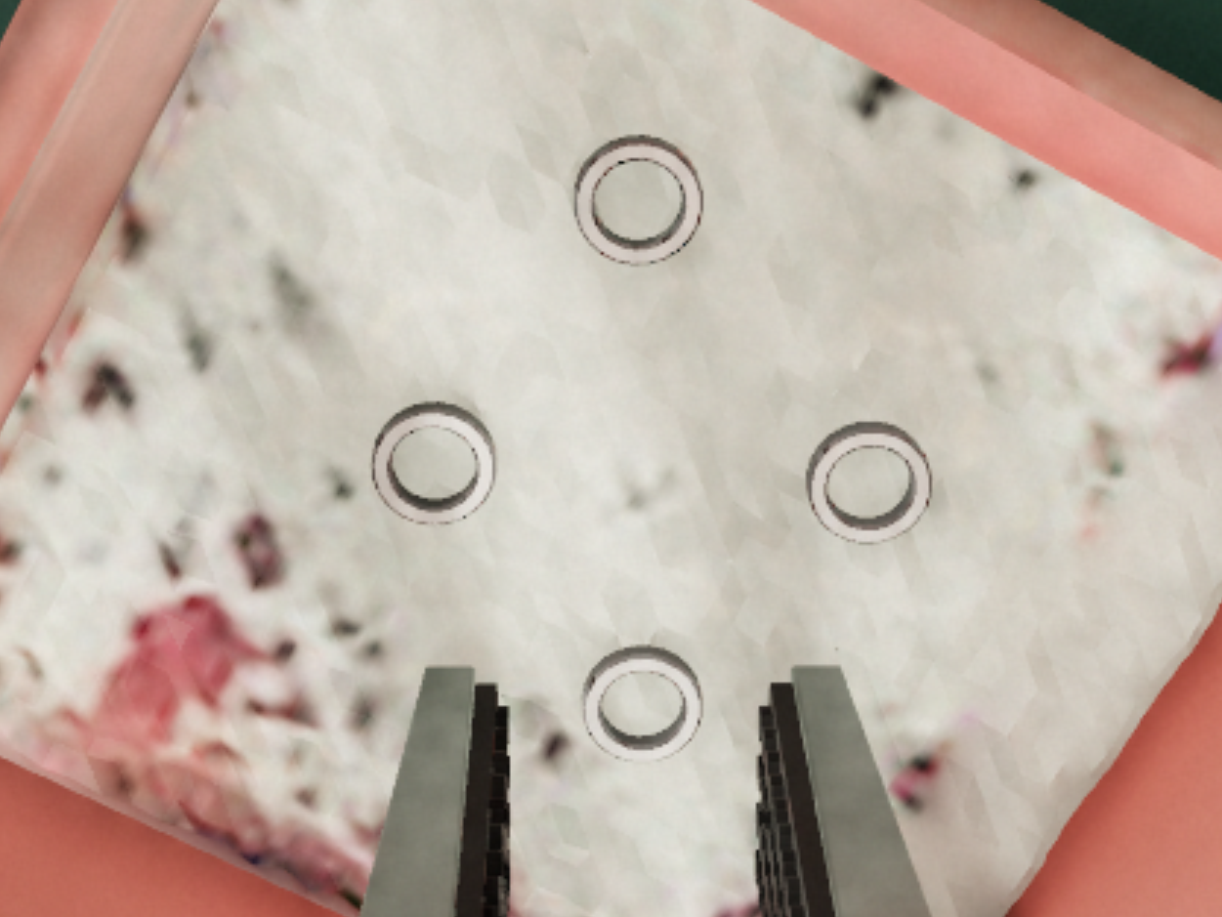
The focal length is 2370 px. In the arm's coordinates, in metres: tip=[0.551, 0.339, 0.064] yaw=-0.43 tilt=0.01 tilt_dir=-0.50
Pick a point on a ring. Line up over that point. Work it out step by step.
Ring: at (918, 496)
Going straight down, the gripper lands at: (628, 728)
Offset right in the picture ≈ 0.025 m
Offset up in the picture ≈ 0.024 m
Picture right, in the arm's axes = (cos(yaw), sin(yaw)) = (cos(-0.43), sin(-0.43)) = (0.909, -0.417)
Picture up, in the arm's axes = (-sin(yaw), cos(yaw)) = (0.417, 0.909)
Move = offset right × picture right + offset up × picture up = 0.025 × (0.909, -0.417) + 0.024 × (0.417, 0.909) = (0.033, 0.011) m
Goal = tip + move = (0.551, 0.339) + (0.033, 0.011) = (0.584, 0.350) m
Distance to move = √(0.033² + 0.011²) = 0.035 m
Lined up before moving (within 0.02 m)? 0.035 ≥ 0.02, so no
